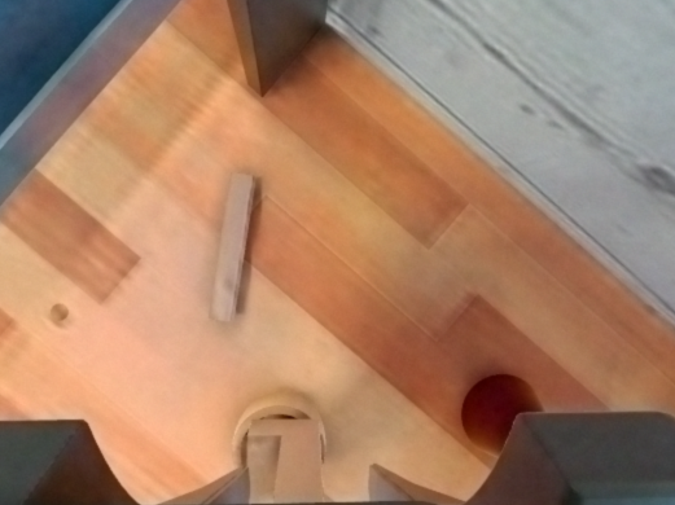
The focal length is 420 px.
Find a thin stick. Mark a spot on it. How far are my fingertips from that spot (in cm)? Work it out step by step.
Where the fingertips would meet: pixel (309, 476), depth ≈ 14.6 cm
Thin stick: pixel (231, 245), depth ≈ 18.6 cm
Forward = object depth − fingertip depth = 18.6 − 14.6 = 4.0 cm
Right of the fingertips ≈ -3.5 cm
Down from the fingertips ≈ -8.0 cm
Total distance = √(forward² + right² + down²) = √(4.0² + (-3.5)² + (-8.0)²) = 9.6 cm
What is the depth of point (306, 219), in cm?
19.6
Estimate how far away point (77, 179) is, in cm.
19.3
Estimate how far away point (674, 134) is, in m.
0.107
